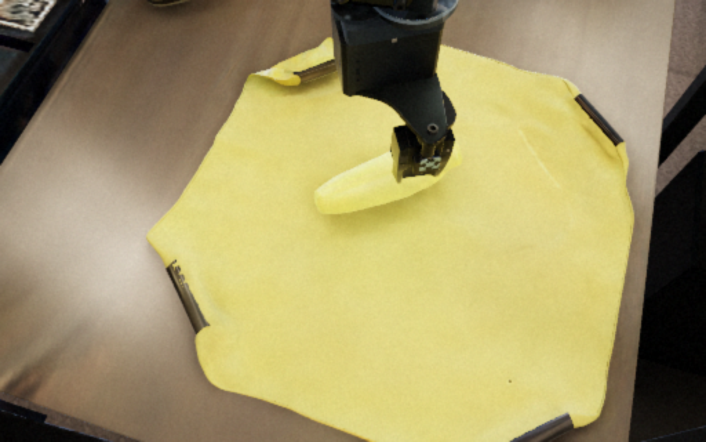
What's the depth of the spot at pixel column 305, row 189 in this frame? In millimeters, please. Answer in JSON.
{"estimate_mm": 417}

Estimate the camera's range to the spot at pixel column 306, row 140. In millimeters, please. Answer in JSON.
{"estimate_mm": 435}

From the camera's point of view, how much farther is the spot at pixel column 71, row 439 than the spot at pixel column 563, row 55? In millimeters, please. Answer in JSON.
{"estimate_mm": 221}

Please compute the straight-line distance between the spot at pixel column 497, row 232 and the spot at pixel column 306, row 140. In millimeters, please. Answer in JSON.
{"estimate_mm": 150}

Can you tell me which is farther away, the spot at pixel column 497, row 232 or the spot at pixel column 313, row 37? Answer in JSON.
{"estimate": "spot at pixel column 313, row 37"}

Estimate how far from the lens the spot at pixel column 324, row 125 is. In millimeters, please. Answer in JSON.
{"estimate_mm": 441}

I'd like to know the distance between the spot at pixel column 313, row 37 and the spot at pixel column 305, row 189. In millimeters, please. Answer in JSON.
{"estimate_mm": 139}

